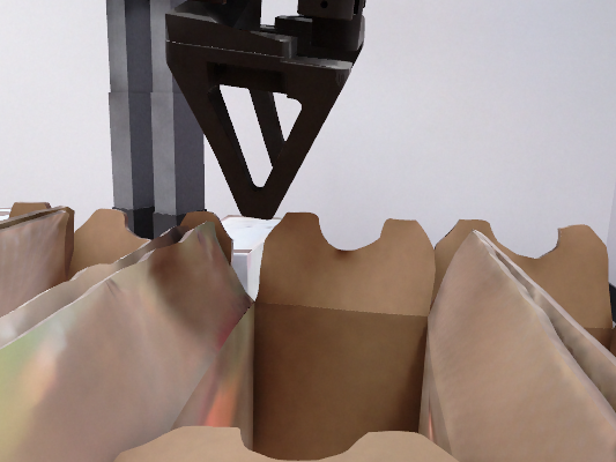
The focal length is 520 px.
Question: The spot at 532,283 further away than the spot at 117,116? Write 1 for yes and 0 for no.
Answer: 0

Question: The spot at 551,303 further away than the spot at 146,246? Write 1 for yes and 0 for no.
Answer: 0

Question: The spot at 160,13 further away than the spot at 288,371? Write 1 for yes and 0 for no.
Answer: 1

